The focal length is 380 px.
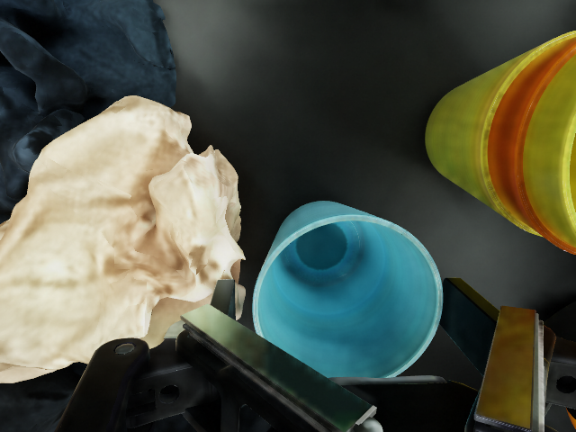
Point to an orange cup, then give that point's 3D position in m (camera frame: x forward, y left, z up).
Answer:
(508, 182), at (0.129, -0.075, 0.011)

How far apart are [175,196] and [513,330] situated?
0.395 feet

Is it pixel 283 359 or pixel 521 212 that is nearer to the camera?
pixel 283 359

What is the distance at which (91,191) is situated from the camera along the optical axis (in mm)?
163

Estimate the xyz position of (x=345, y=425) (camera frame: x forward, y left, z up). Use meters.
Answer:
(0.069, -0.010, -0.038)

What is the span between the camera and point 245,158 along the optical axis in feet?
0.73

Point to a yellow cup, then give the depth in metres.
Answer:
(469, 117), 0.155 metres

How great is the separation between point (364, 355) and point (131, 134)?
148mm

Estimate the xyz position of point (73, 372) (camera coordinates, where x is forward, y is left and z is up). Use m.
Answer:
(0.227, 0.128, -0.093)

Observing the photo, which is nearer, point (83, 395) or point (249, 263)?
point (83, 395)

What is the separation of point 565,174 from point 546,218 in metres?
0.02

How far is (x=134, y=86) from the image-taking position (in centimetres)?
20.5

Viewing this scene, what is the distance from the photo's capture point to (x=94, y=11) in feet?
0.63

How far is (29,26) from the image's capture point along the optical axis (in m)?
0.19

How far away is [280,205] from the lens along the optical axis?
0.23 metres

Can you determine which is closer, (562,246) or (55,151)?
(562,246)

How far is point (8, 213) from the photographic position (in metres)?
0.21

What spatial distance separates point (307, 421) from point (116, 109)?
0.16 m

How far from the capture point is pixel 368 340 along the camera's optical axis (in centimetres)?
18.4
